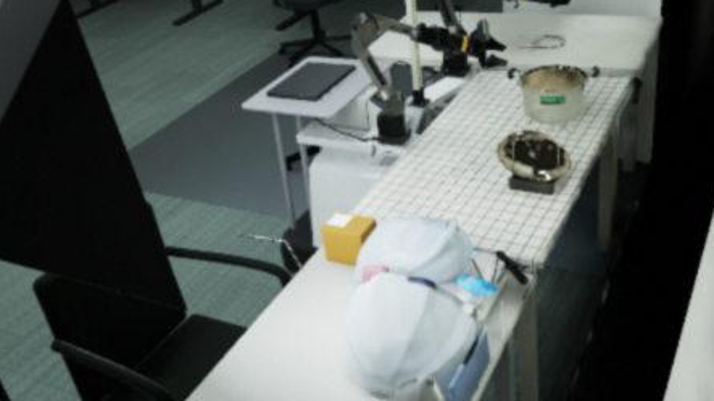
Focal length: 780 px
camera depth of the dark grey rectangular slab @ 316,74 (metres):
3.1
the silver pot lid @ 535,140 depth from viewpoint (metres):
2.3
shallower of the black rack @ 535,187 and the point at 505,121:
black rack @ 535,187
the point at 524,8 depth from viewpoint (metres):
3.7
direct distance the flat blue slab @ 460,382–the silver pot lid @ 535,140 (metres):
0.9
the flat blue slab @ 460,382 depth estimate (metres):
1.6
